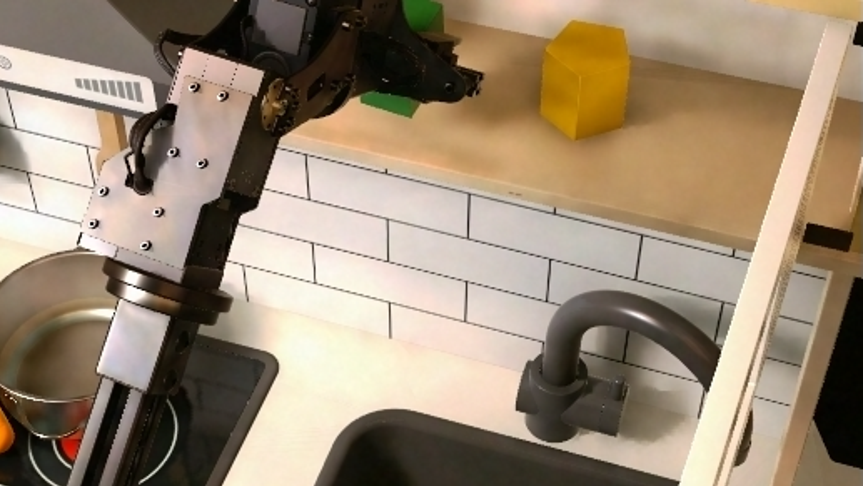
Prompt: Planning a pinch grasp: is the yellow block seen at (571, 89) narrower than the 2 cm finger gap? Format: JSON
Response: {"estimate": false}

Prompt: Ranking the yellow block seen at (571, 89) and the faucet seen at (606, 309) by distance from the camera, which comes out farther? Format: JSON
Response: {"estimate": "faucet"}

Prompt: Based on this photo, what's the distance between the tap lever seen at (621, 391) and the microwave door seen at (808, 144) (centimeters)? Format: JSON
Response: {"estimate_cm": 36.8}

